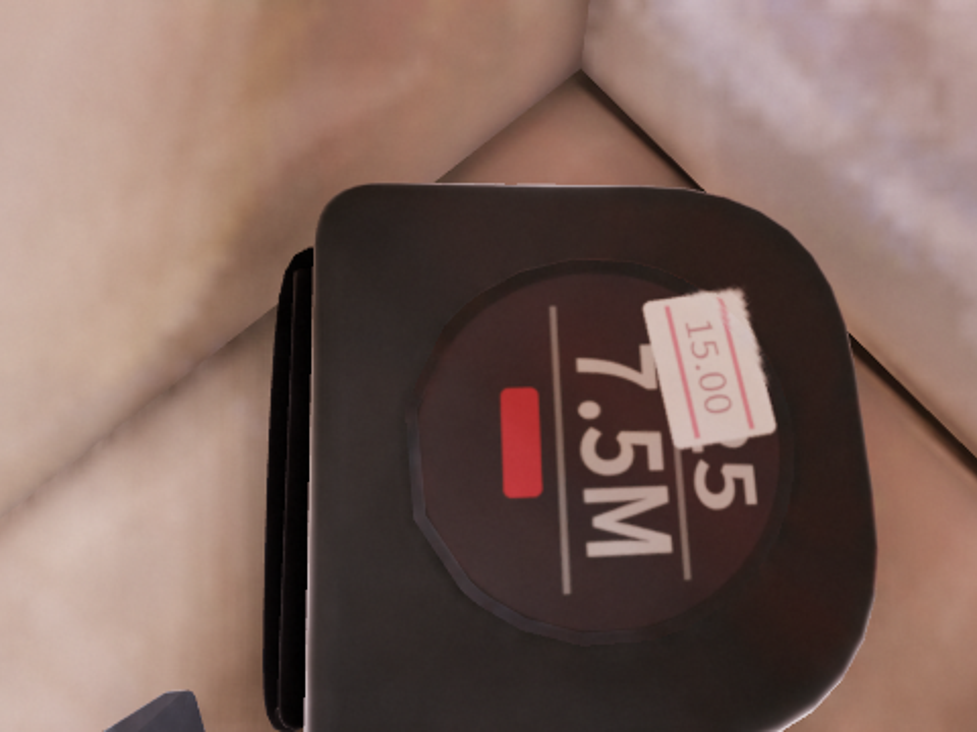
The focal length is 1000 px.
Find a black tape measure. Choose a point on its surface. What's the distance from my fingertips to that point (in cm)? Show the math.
Where the fingertips would meet: pixel (599, 705), depth ≈ 11.4 cm
Black tape measure: pixel (493, 505), depth ≈ 13.3 cm
Ahead = object depth - fingertip depth = 13.3 - 11.4 = 1.9 cm
Right of the fingertips ≈ -1.4 cm
Down from the fingertips ≈ -2.0 cm
Total distance = √(ahead² + right² + down²) = √(1.9² + (-1.4)² + (-2.0)²) = 3.1 cm
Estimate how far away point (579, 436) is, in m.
0.137
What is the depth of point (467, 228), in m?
0.144
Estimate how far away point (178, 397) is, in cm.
17.1
